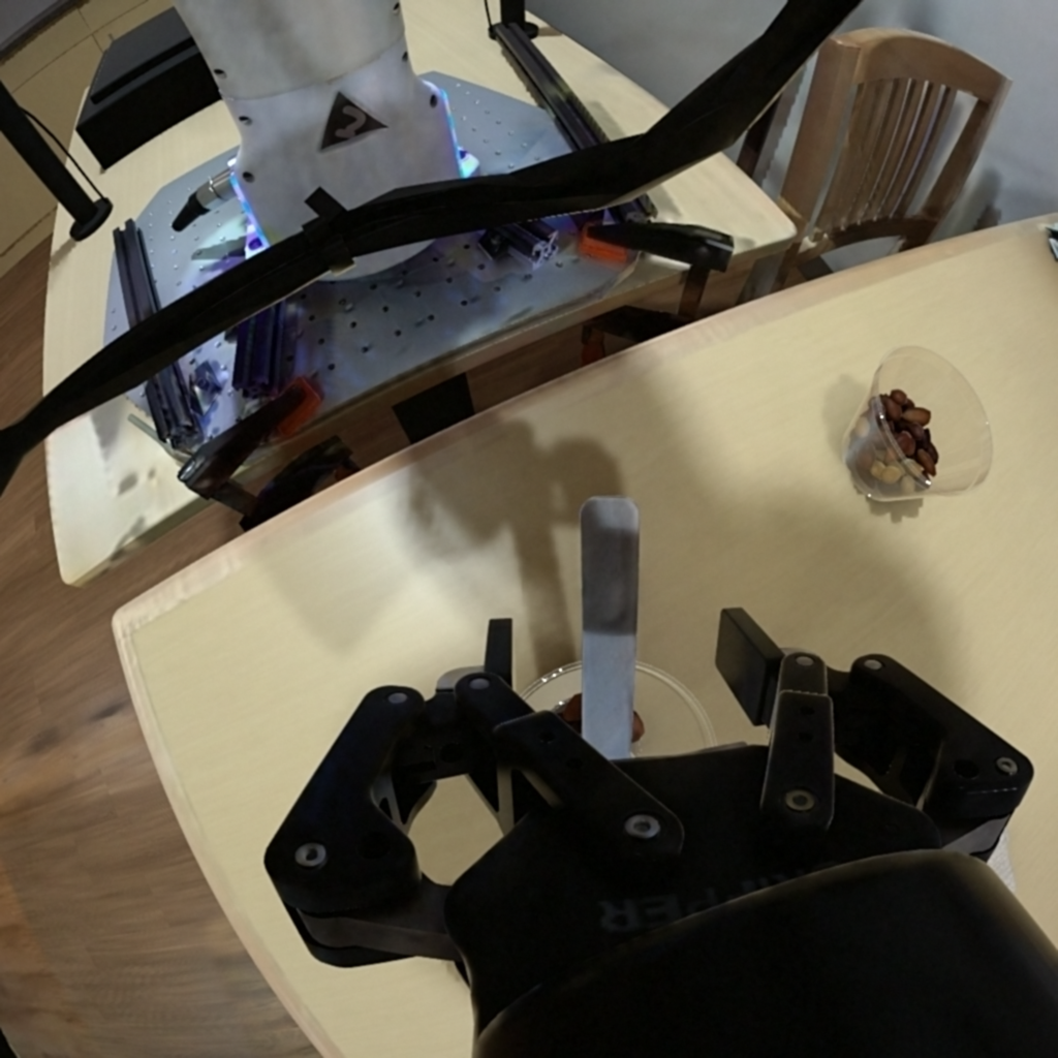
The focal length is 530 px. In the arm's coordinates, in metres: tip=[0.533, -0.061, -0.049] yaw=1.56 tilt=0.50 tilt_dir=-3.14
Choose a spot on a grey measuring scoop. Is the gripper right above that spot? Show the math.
Grey measuring scoop: at (600, 652)
Where the gripper would land: (611, 636)
Error right in the image ≈ -0.003 m
Error up in the image ≈ -0.005 m
Image right, in the arm's axes = (cos(yaw), sin(yaw)) = (cos(1.56), sin(1.56)) = (0.011, 1.000)
Image up, in the arm's axes = (-sin(yaw), cos(yaw)) = (-1.000, 0.011)
Move = error right × image right + error up × image up = -0.003 × (0.011, 1.000) + (-0.005) × (-1.000, 0.011) = (0.005, -0.003) m
Target = tip + move = (0.533, -0.061) + (0.005, -0.003) = (0.538, -0.064) m
Length of the move = √(0.005² + (-0.003)²) = 0.006 m
Lined up (within 0.02 m)? 0.006 < 0.02, so yes
